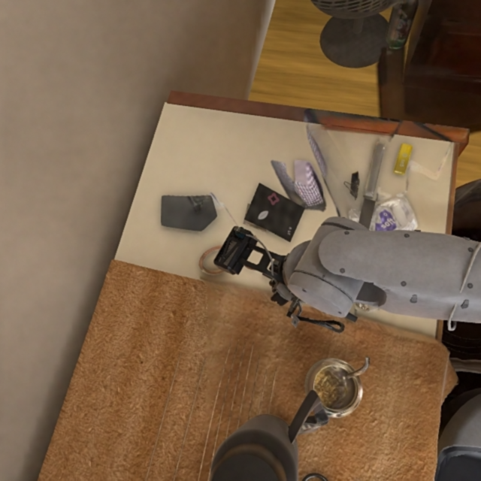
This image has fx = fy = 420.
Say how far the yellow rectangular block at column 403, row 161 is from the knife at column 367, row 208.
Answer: roughly 11.3 cm
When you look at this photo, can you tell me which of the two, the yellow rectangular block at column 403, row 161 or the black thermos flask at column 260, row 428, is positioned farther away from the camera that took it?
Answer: the yellow rectangular block
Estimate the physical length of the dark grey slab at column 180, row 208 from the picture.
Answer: roughly 10.8 cm
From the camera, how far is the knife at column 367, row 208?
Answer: roughly 76.1 cm
